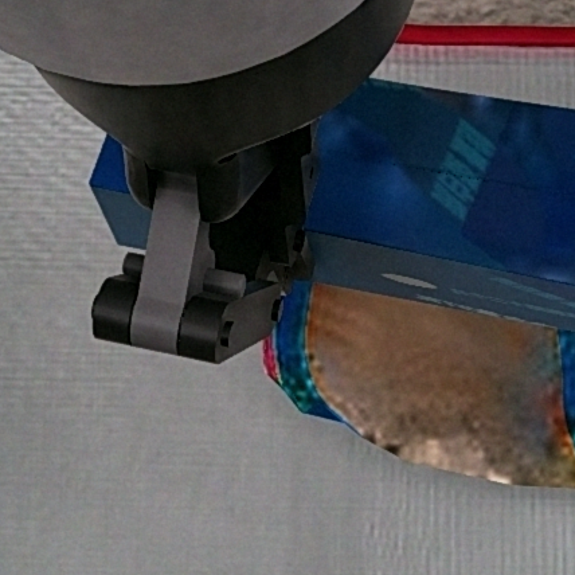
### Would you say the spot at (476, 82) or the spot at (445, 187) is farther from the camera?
The spot at (476, 82) is further away.

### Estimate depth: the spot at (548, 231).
It's roughly 36.3cm from the lens.

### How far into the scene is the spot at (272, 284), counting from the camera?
The camera is 34.2cm from the spot at (272, 284).

